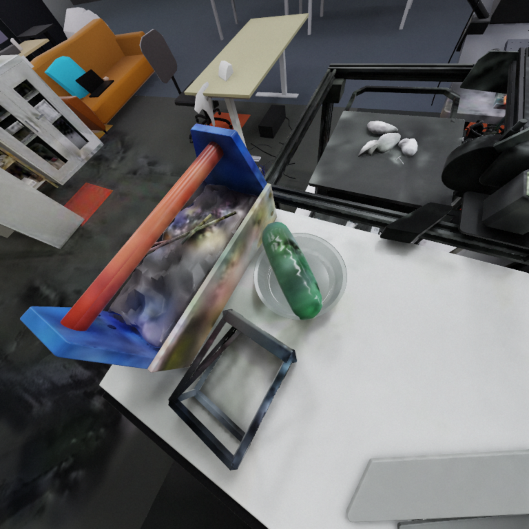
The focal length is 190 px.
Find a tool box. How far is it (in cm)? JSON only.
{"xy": [194, 232], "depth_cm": 23.5}
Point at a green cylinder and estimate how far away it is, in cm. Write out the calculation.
Pixel: (295, 259)
Opposite edges: (256, 260), (343, 293)
Size in pixels = √((343 − 256)² + (293 − 260)²) = 93 px
Actual size ≈ 11.2 cm
Distance from the camera = focal length × actual size ÷ size in pixels = 190 × 11.2 ÷ 93 = 22.9 cm
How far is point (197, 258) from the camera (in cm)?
23.1
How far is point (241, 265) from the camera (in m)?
0.258
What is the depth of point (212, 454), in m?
0.200
